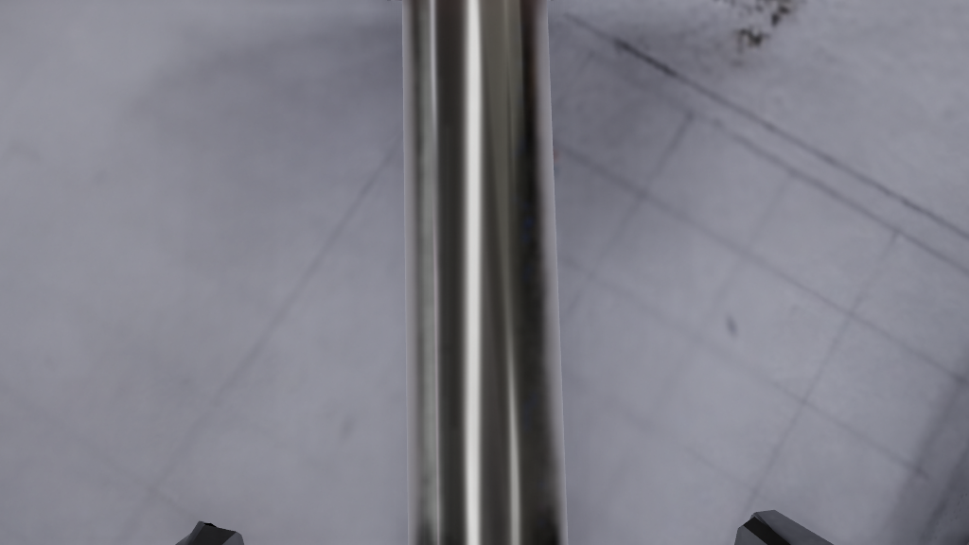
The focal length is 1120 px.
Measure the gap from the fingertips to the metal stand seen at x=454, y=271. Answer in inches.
~1.2 inches.

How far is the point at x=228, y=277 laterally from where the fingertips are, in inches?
Left: 1.8 inches.

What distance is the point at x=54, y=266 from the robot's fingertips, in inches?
~4.6 inches.

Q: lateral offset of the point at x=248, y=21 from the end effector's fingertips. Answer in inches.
Left: 1.7 inches.

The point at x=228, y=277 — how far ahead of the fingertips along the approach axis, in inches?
~3.1 inches.

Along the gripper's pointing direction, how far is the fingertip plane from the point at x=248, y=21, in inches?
~4.8 inches.

